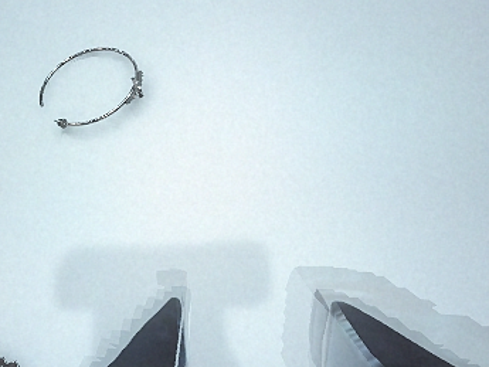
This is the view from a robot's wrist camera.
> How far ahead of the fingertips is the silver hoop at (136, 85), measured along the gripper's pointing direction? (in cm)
19.2 centimetres
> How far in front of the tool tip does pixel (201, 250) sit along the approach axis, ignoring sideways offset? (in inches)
5.2 inches
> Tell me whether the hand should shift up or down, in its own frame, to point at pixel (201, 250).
down
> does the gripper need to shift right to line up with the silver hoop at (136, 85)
no
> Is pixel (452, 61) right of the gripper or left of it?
right
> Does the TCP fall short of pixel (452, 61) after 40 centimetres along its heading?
no
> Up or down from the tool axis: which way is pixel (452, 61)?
up
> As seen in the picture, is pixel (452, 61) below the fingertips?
no
